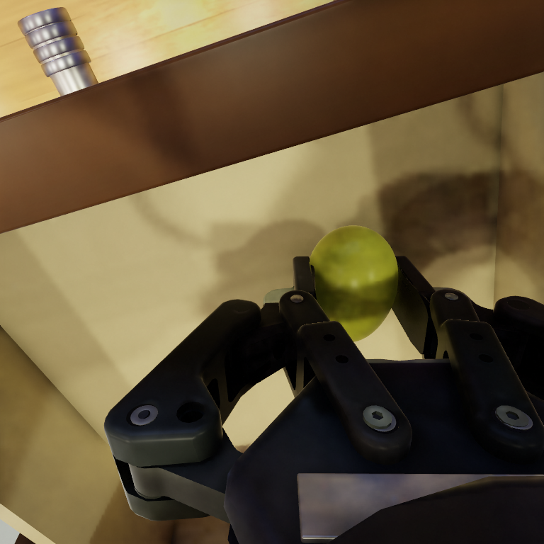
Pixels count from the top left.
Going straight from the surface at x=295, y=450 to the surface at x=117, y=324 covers 18cm.
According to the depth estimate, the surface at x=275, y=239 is 19cm from the camera.
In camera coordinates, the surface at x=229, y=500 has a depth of 7cm.
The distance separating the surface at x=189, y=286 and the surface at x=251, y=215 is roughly 6cm.
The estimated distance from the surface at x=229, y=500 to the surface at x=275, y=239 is 14cm.
